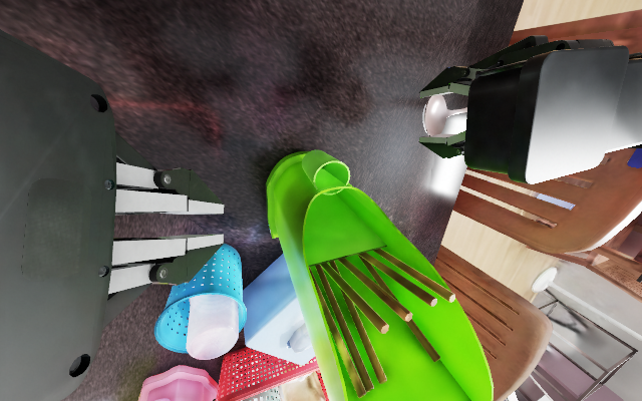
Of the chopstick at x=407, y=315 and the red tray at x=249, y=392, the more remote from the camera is the red tray.
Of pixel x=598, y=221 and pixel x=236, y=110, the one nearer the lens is pixel x=236, y=110.
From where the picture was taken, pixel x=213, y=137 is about 27.4 centimetres away.
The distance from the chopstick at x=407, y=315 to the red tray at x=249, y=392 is 35.6 centimetres.
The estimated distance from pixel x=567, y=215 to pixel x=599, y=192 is 5.5 centimetres.
